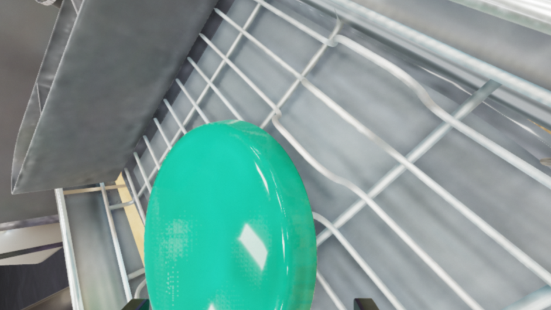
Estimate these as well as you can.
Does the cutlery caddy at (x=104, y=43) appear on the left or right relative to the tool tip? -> left
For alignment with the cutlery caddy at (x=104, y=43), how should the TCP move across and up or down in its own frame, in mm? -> It's 124 mm left and 158 mm up.
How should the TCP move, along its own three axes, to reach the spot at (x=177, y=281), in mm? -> It's 60 mm left, 28 mm down and 72 mm forward in the gripper's frame.
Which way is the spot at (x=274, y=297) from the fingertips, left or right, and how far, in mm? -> About 11 mm right.
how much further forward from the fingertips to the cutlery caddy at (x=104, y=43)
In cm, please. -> Still 5.7 cm.
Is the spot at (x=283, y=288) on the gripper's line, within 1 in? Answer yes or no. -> Yes
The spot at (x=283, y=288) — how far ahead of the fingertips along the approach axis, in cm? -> Roughly 1.4 cm.
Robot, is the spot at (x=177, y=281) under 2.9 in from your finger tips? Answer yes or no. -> No
